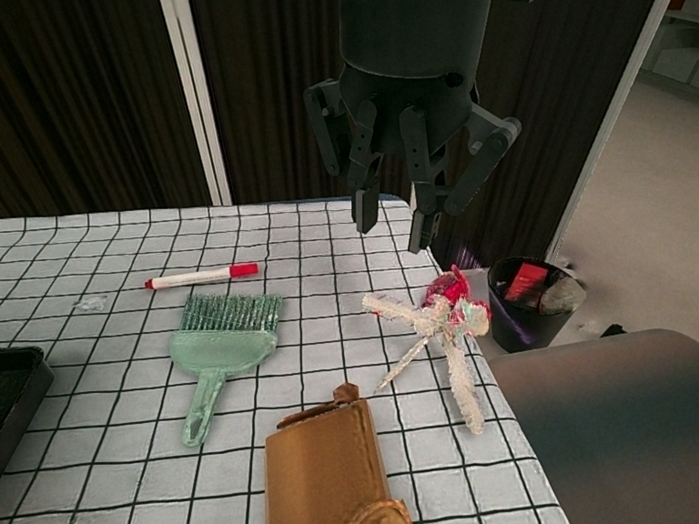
distance camera the point at [524, 217]
About 119.7 cm.
Check which of the brown package at [329, 482] and the point at [567, 374] is farther from the camera.
The point at [567, 374].
Given 200 cm, is the crumpled paper at [564, 287] nearer the camera than that? Return a boolean.
True
Taking 100 cm as the threshold, is the point at [626, 488] beyond it from the camera? Return a boolean.
False
